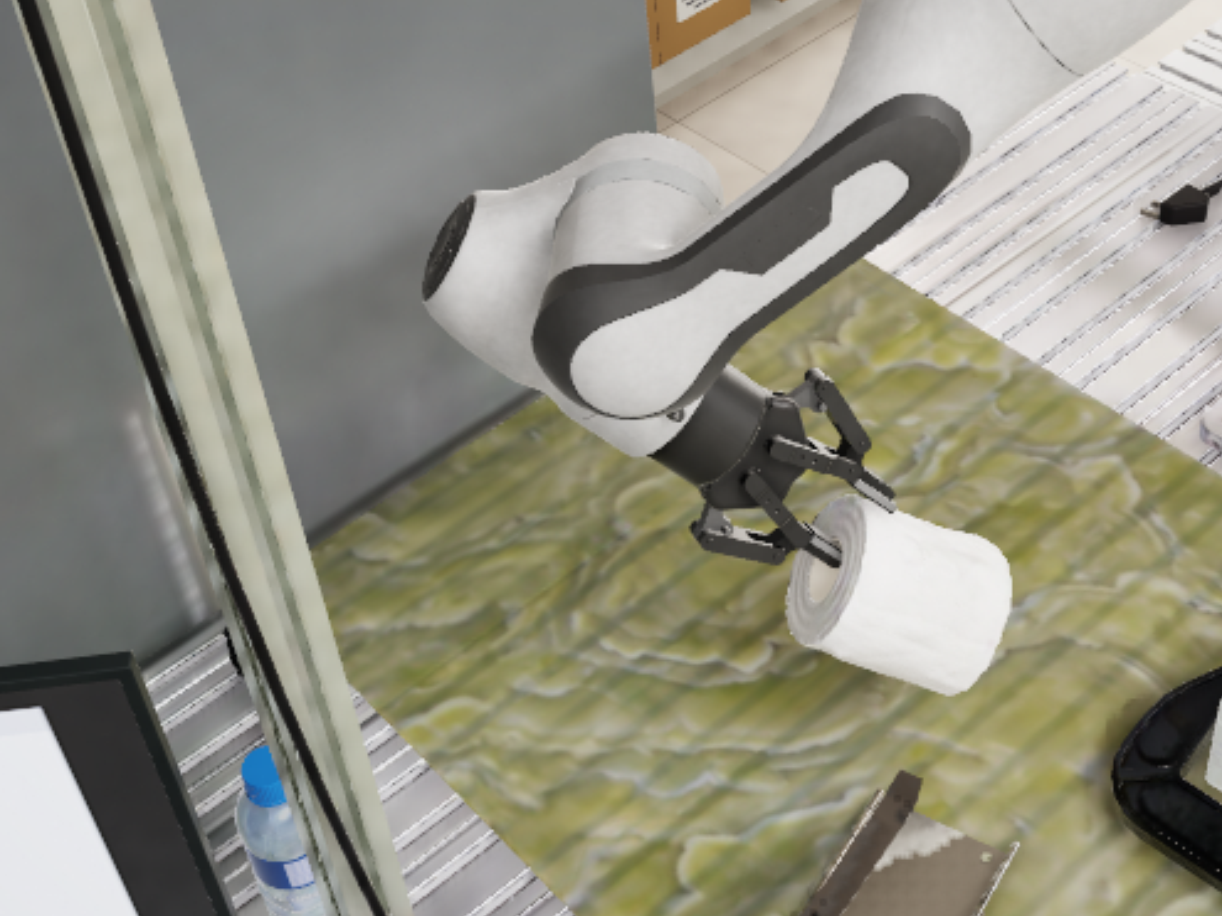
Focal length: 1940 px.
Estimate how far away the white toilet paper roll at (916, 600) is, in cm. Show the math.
True size ≈ 14.4 cm
Opposite edges: (795, 559), (1001, 629)
Size in the image = √((1001 − 795)² + (629 − 559)²) = 218 px
Distance from the camera = focal length × true size ÷ size in the image = 1940 × 14.4 ÷ 218 = 128.1 cm
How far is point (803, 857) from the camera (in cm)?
126.0
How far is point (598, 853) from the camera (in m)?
1.281
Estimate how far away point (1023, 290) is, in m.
1.642
